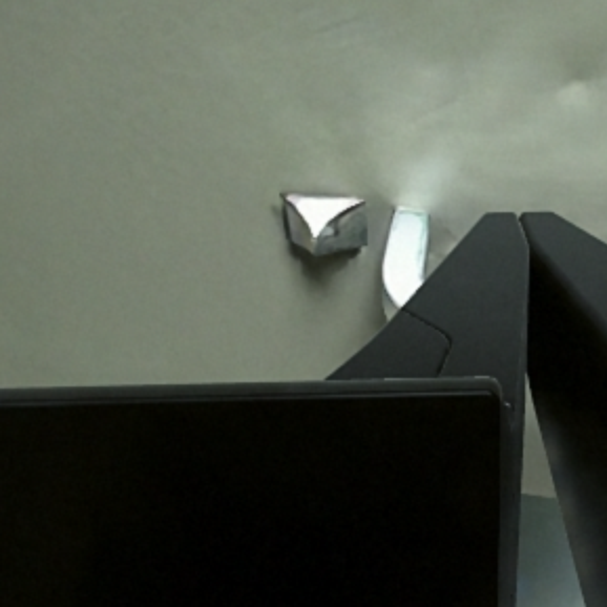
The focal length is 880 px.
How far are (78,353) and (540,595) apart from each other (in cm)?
74.7

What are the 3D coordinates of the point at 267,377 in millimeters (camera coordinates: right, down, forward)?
(-8, 18, 233)

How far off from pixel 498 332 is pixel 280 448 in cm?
3.6

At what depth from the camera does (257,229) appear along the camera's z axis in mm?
196

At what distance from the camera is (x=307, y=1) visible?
0.496 feet

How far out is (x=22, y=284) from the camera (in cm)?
23.2

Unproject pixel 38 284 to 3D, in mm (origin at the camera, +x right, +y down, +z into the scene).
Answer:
(-63, -6, 230)

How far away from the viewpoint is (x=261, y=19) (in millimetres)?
157

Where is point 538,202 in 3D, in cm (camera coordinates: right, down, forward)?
(4.6, -2.0, 16.9)

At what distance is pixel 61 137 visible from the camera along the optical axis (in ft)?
0.63

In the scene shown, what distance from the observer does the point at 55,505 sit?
0.131ft

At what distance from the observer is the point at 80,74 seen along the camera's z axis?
178 mm

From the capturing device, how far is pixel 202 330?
0.23m

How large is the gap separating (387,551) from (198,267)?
0.570 feet

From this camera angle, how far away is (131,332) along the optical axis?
0.768 ft
